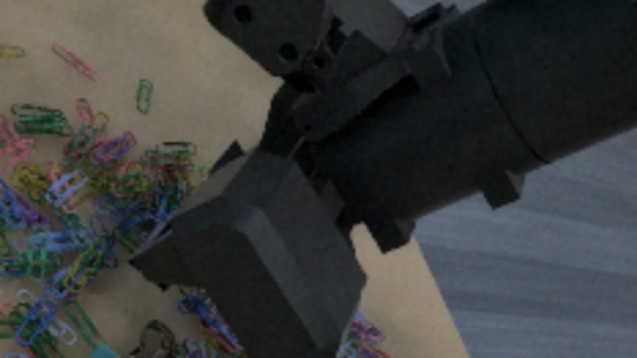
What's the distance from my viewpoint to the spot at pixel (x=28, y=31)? approx. 49.4 centimetres
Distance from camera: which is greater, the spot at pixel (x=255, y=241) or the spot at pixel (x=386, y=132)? the spot at pixel (x=386, y=132)
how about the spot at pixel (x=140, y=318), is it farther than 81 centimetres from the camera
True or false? false
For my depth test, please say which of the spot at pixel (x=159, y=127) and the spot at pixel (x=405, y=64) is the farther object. the spot at pixel (x=159, y=127)
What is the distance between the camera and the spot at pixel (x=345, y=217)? approx. 35.5 centimetres
